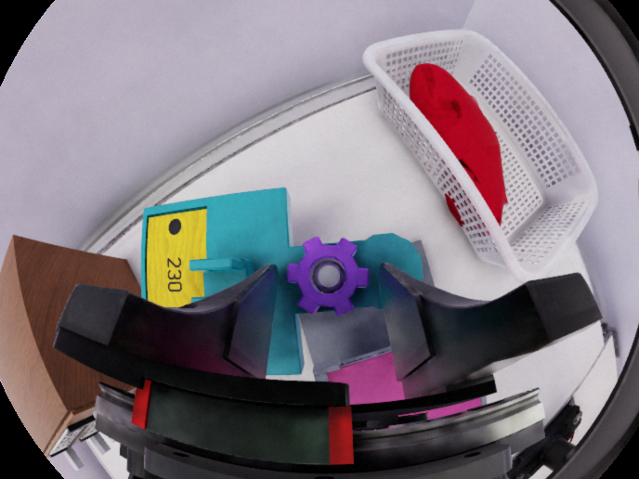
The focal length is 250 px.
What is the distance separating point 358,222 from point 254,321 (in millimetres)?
231

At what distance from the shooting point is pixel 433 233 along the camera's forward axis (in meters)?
0.306

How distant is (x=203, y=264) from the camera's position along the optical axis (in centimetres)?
13.0

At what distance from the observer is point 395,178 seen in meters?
0.321

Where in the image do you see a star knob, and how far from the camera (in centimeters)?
(312, 248), 14.7 centimeters

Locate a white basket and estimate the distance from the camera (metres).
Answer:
(472, 54), 0.288 metres

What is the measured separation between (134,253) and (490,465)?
433 mm

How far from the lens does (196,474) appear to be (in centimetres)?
1.8

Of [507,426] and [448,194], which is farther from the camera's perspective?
[448,194]

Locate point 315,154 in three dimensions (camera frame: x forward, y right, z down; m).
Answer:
(0.331, -0.006, -0.117)

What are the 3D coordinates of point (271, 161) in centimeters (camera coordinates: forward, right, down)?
(33.2, -6.7, -10.7)

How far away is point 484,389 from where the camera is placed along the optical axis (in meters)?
0.060

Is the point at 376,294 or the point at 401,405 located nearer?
the point at 401,405

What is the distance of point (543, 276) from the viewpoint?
0.188 m

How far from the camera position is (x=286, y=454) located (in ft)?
0.071

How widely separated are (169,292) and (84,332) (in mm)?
158

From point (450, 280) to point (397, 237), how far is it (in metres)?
0.182

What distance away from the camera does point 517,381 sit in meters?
0.260

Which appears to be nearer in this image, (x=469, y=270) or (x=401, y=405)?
(x=401, y=405)
